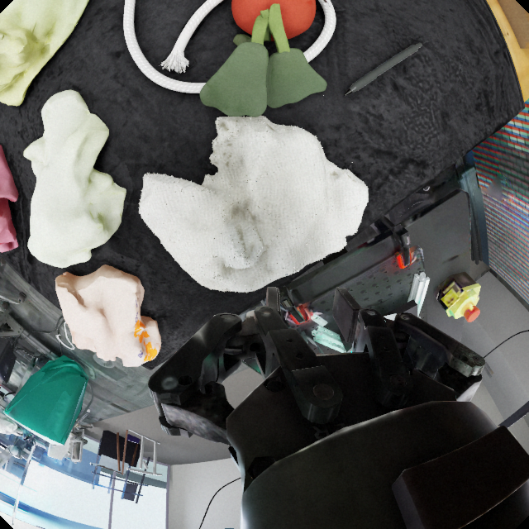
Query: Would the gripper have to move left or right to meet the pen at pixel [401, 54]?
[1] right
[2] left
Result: [1]
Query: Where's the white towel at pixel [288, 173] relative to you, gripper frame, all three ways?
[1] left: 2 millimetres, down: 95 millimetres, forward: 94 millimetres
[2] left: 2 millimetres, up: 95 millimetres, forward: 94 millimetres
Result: [2]
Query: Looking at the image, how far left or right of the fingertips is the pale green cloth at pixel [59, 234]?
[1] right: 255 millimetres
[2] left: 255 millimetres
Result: [2]
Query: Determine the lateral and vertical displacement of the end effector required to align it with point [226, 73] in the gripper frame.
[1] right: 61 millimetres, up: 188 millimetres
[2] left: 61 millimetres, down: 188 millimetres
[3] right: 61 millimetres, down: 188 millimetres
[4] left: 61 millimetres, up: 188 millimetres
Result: [4]
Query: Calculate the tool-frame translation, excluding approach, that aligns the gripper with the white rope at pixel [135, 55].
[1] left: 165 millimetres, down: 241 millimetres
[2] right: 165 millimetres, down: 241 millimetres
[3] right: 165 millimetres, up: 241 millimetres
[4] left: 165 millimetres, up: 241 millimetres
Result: [4]
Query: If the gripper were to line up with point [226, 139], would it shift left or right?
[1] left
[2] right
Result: [1]
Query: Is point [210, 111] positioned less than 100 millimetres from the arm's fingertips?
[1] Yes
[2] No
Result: [2]
